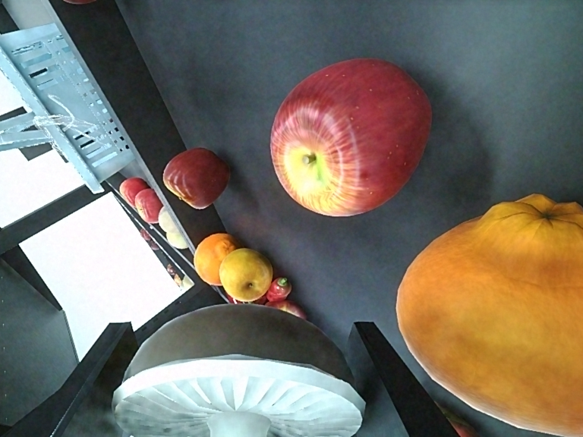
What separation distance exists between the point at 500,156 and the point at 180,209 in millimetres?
494

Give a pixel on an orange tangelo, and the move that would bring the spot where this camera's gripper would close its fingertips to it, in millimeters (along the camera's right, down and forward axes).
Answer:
(574, 338), offset (112, 2, 21)

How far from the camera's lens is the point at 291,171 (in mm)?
169

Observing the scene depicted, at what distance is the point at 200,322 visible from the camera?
0.074m

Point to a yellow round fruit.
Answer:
(248, 273)

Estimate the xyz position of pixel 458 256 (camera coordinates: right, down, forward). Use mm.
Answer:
(70, 16, 144)

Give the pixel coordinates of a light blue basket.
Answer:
(64,101)

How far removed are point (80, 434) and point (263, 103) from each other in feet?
0.873

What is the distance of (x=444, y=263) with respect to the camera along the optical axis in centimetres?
14.6

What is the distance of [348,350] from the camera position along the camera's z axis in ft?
0.329

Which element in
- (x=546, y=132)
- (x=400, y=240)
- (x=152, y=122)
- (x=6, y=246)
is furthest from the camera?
(x=6, y=246)

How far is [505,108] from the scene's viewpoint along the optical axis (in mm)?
156

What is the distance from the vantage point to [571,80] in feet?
0.442

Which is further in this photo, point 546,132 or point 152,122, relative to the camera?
point 152,122

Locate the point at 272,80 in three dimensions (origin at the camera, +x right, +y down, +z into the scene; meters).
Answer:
(-0.017, -0.111, 0.256)

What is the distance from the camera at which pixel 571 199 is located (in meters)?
0.161

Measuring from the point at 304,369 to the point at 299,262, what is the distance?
37.4 cm

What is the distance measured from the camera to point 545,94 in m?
0.143

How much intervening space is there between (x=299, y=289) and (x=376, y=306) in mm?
171

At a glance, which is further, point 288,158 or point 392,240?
point 392,240
